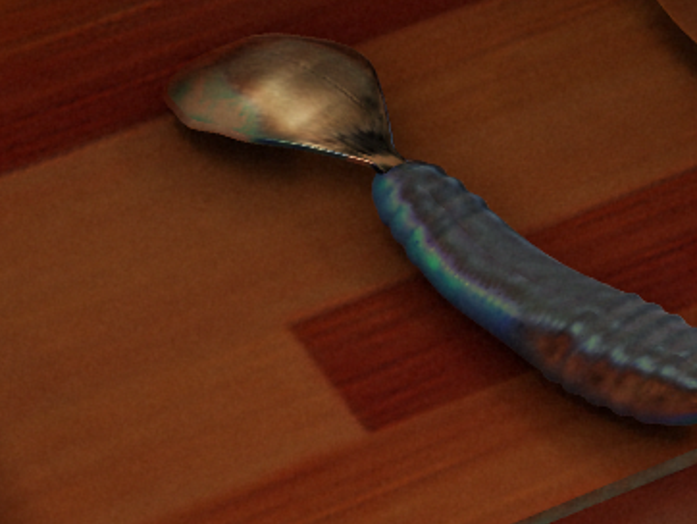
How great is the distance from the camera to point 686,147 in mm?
758

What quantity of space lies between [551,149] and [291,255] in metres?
0.053

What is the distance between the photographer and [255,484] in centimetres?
70.0

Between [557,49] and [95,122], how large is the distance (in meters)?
0.086

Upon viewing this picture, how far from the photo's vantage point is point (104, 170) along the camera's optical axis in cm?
75.7

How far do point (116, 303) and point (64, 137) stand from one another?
45 mm

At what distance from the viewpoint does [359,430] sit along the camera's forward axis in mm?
708

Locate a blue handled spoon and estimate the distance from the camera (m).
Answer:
(220, 85), 0.750 m

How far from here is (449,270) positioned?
28.50 inches

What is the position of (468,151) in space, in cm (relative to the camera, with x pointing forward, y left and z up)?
(75.9, -2.1, 2.0)

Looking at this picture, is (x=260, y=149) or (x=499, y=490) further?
(x=260, y=149)

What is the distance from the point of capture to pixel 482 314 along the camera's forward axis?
2.358 ft

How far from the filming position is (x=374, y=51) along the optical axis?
2.556 feet

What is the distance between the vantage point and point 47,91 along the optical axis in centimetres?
77.3

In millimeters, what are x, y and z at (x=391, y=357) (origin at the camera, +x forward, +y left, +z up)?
(721, -7, -16)

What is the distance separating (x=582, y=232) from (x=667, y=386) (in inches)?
2.22
